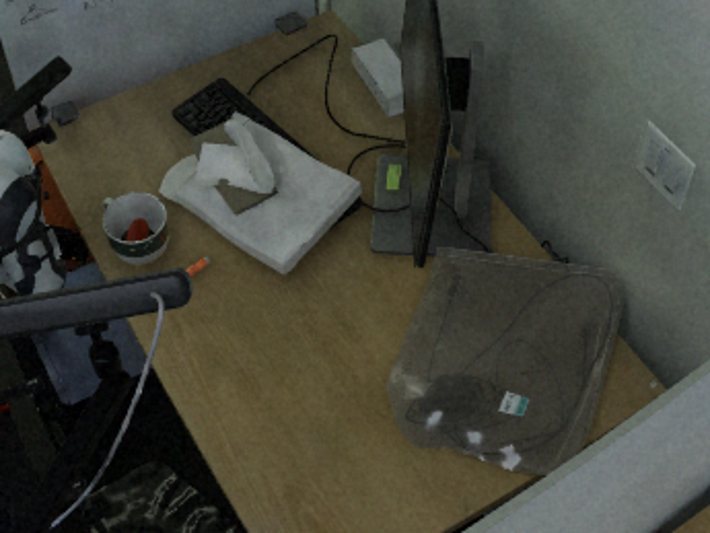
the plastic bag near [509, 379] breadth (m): 0.35
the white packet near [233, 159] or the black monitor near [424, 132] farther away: white packet
